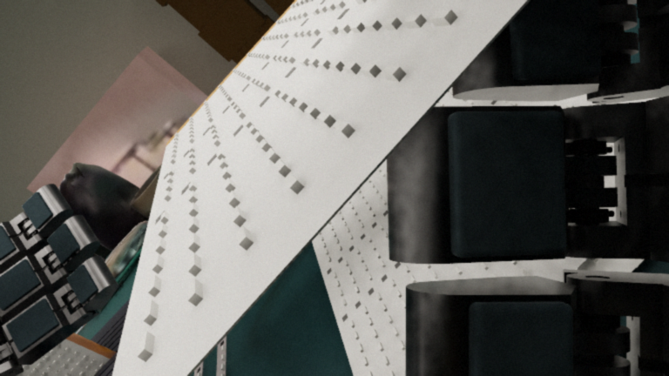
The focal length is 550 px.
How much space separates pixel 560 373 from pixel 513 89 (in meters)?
0.050

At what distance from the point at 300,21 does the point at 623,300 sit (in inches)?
5.68

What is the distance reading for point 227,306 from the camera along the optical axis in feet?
0.210

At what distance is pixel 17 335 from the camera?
1.198 ft

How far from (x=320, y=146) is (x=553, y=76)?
47mm

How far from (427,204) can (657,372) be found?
47 millimetres

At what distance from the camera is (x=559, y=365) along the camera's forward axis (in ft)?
0.268

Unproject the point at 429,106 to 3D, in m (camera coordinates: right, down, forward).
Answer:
(0.010, -0.009, 0.059)

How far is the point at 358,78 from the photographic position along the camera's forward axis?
0.088 meters

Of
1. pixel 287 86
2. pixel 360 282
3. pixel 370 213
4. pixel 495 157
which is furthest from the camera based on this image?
pixel 370 213

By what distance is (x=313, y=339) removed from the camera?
32.1 cm

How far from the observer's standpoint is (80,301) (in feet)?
1.195

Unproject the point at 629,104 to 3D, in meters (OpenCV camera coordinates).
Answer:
(0.050, -0.014, 0.093)

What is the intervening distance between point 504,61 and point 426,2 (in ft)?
0.065

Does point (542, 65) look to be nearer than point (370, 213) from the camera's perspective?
Yes

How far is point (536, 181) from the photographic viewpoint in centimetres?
8.4

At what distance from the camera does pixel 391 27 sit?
92 millimetres

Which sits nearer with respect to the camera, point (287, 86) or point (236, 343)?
point (287, 86)

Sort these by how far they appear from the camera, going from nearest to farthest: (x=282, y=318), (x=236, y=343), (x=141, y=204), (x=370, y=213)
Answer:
(x=370, y=213) → (x=282, y=318) → (x=236, y=343) → (x=141, y=204)

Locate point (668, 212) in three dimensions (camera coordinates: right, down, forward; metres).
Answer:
(0.053, 0.004, 0.087)

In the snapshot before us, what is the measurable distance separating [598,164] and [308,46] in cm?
8.1

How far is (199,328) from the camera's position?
0.217 feet

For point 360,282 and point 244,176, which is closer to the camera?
point 244,176
